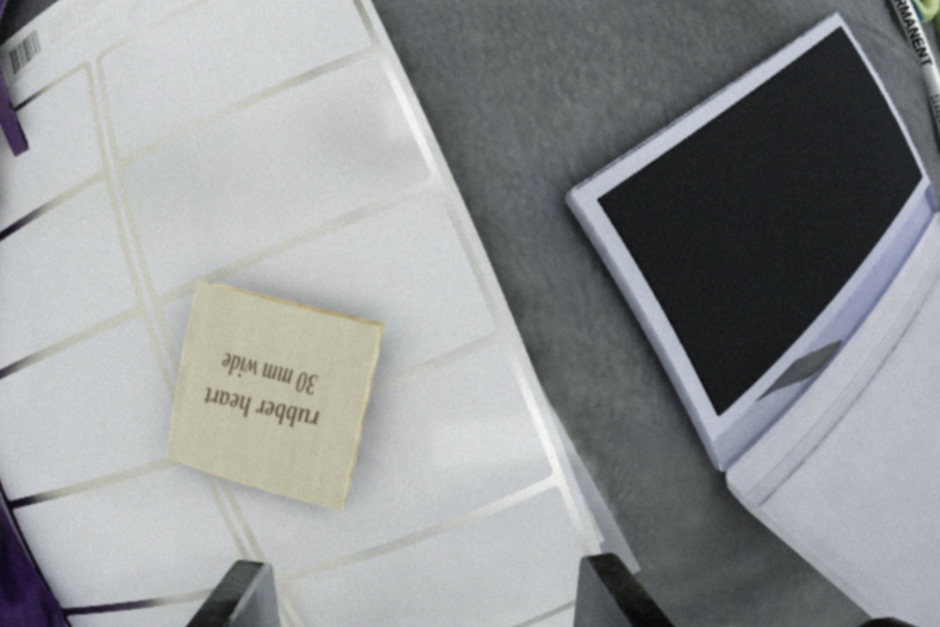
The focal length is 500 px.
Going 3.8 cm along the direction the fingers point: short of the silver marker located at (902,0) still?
Yes.
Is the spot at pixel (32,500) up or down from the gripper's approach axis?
The gripper should go down.
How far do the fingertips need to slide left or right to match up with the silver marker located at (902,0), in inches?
Approximately 11.1 in to the right.
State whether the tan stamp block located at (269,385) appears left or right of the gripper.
Left.
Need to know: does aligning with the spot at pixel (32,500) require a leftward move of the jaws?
Yes.
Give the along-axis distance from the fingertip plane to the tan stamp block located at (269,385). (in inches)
1.4 in.
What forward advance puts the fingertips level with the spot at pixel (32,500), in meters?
0.061 m ahead.
